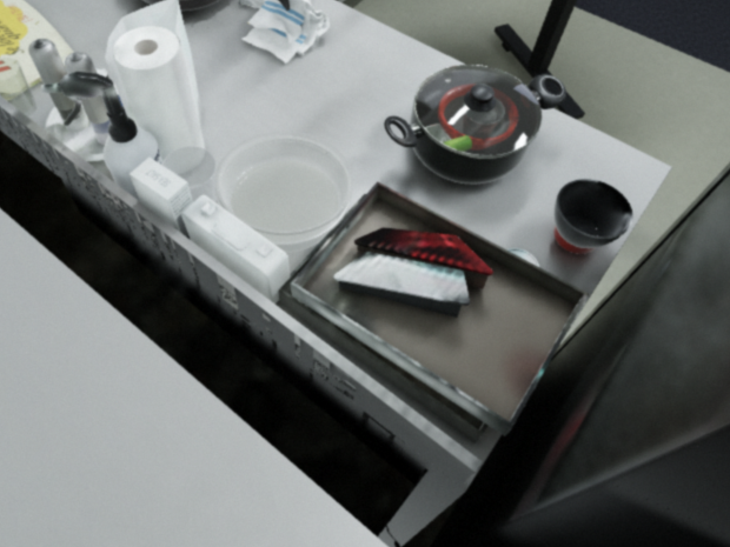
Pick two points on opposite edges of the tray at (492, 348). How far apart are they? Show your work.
Actual span ~ 41.0 cm
Opposite edges: (338, 228), (547, 365)
Span in pixels = sqrt((547 - 338)**2 + (365 - 228)**2) = 250 px
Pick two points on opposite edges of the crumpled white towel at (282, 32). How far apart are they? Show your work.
Actual span ~ 14.5 cm
Opposite edges: (268, 51), (307, 0)
Span in pixels = sqrt((307 - 268)**2 + (51 - 0)**2) = 64 px
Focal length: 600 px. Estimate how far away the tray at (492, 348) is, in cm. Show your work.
Distance = focal length * actual span / span in pixels = 600 * 41.0 / 250 = 98.4 cm
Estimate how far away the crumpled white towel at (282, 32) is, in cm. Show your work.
Distance = focal length * actual span / span in pixels = 600 * 14.5 / 64 = 135.9 cm
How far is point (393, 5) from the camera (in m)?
2.991
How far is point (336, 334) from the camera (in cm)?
100.2
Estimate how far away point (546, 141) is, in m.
1.274
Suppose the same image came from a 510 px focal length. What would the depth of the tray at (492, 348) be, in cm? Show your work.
Distance = focal length * actual span / span in pixels = 510 * 41.0 / 250 = 83.6 cm
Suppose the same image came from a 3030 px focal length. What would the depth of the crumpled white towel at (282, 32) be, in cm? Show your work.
Distance = focal length * actual span / span in pixels = 3030 * 14.5 / 64 = 686.5 cm
